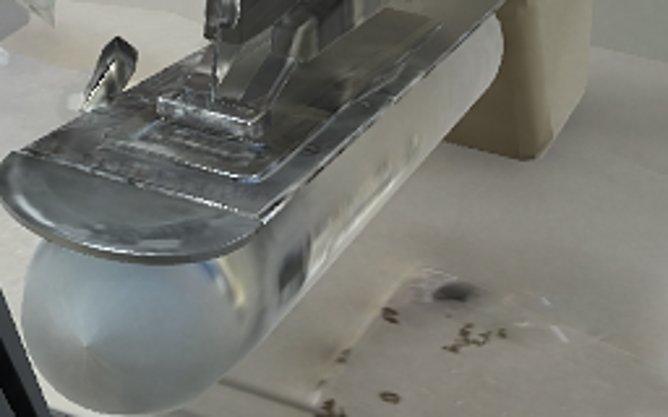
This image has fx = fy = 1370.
How far away from the viewer does the surface at x=160, y=314 sit?
A: 308 millimeters B: 1028 millimeters C: 563 millimeters D: 169 millimeters
=> A
At what distance from the camera does the surface at x=103, y=407 appear?
A: 102 millimeters B: 220 millimeters C: 322 millimeters D: 150 millimeters
=> C
How much depth separates the surface at x=217, y=376 from the surface at x=369, y=92?
A: 70 millimeters B: 33 millimeters
=> A
What distance is the surface at x=410, y=102 from the camera at?
A: 683 millimeters B: 452 millimeters
=> B
How far away from the viewer does the surface at x=369, y=1 sit?
A: 265 millimeters B: 393 millimeters
=> B
Please compute the straight-line distance between the surface at x=369, y=1 and the surface at x=580, y=1.
A: 512 millimeters B: 1486 millimeters C: 301 millimeters D: 872 millimeters
=> C
camera to the surface at x=580, y=1 distance pls
A: 670 millimeters B: 359 millimeters C: 103 millimeters D: 192 millimeters
=> A
